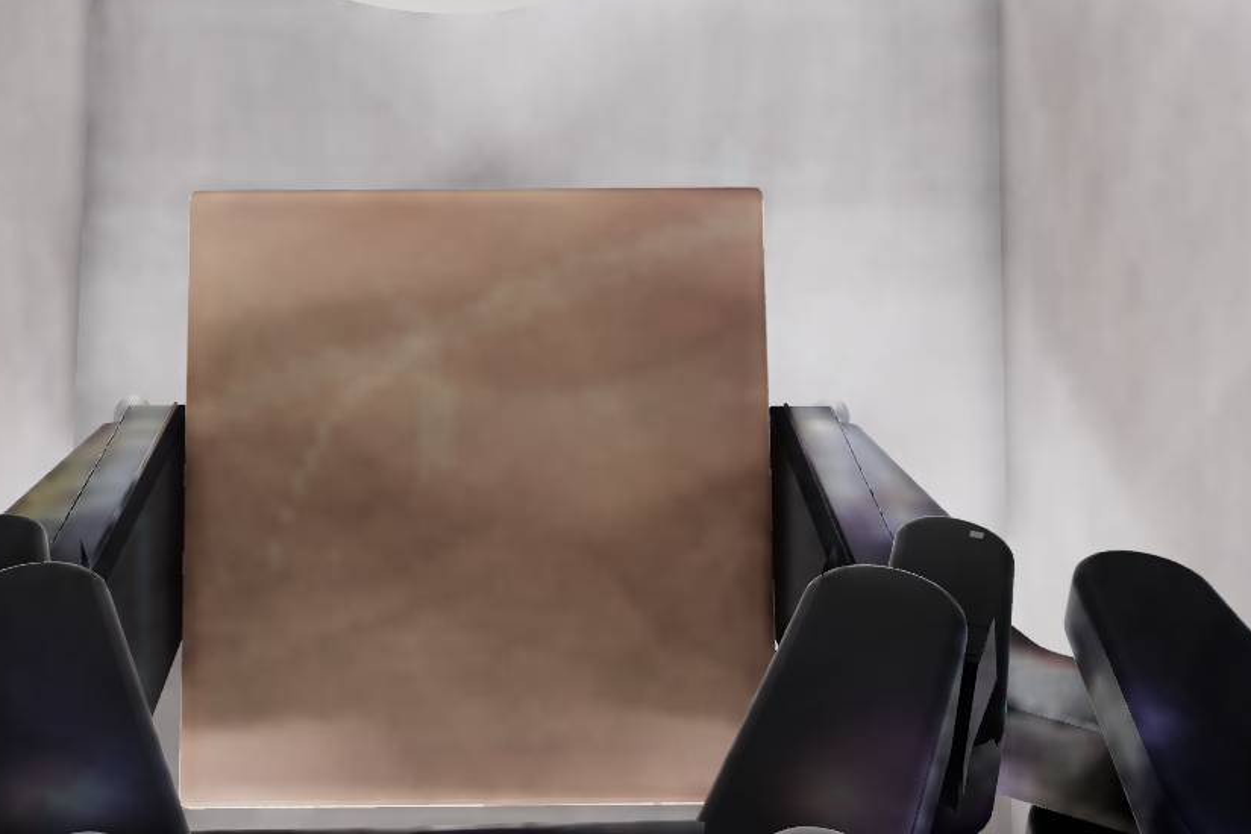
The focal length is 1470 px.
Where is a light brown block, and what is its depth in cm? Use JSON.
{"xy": [381, 423], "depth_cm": 14.0}
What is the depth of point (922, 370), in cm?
22.9
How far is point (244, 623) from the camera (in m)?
0.14
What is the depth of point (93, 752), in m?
0.07
